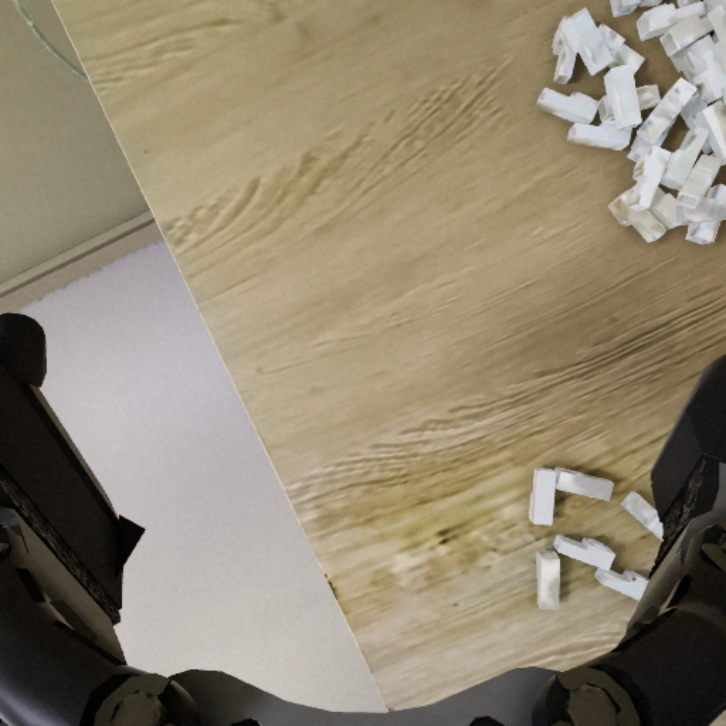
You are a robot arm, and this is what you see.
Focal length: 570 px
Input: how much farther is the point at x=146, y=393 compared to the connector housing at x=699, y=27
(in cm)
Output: Approximately 78.2 cm.
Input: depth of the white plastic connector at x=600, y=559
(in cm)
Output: Approximately 27.1 cm.
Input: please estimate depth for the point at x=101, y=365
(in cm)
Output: Approximately 102.7 cm.
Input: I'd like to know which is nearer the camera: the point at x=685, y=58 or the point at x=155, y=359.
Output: The point at x=685, y=58.
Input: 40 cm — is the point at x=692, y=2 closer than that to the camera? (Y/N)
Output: Y.
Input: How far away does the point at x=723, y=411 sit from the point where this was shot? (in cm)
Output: Approximately 10.0 cm.
